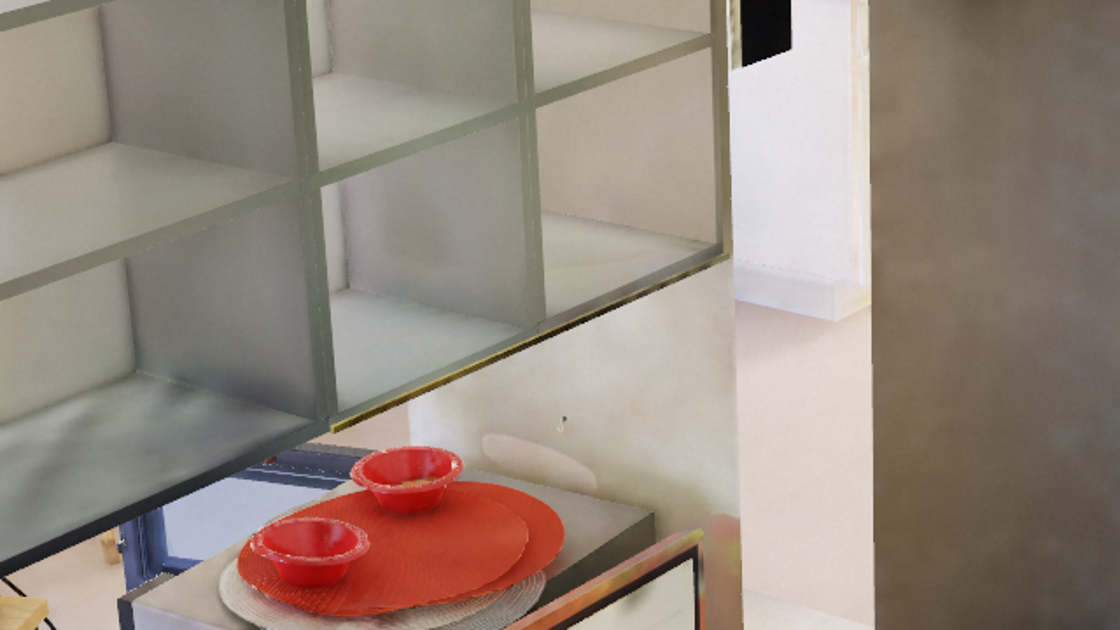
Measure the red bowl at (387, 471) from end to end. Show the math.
True span ≈ 13.6 cm
Edges: (352, 479), (454, 479)
Apparent span = 454 − 352 = 102 px
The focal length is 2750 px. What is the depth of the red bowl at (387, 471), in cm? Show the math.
Depth = focal length × true span ÷ apparent span = 2750 × 13.6 ÷ 102 = 366.7 cm
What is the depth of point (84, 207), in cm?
278.1
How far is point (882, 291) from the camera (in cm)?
476.4
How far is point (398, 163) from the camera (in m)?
3.23
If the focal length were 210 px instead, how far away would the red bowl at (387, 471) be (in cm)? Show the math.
Depth = focal length × true span ÷ apparent span = 210 × 13.6 ÷ 102 = 28.0 cm
